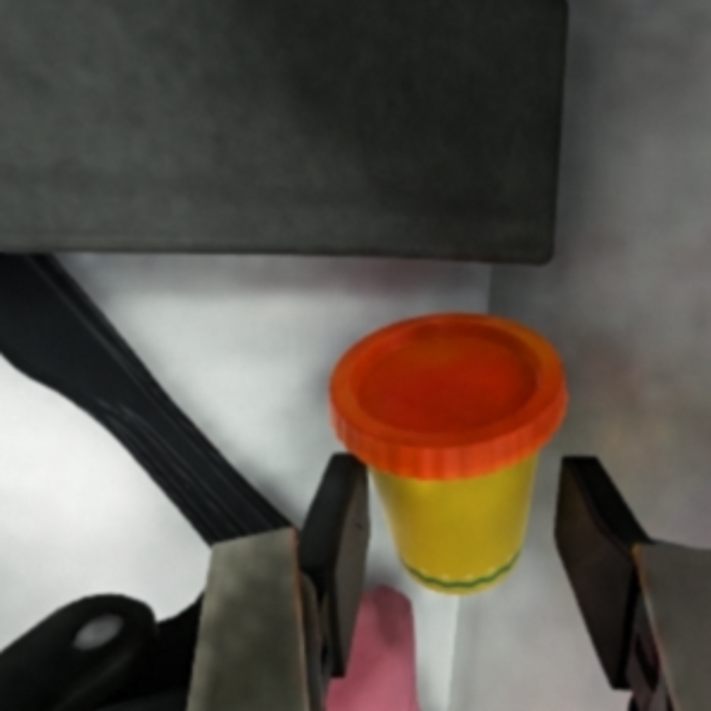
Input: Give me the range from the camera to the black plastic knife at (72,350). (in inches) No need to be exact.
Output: 4 inches
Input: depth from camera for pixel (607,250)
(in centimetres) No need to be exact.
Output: 11 centimetres
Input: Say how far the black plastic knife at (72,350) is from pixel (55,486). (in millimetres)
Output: 28 millimetres
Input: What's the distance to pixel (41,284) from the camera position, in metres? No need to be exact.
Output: 0.10 metres
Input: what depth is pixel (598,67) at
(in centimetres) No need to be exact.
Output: 10 centimetres
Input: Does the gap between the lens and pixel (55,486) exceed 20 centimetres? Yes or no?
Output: no
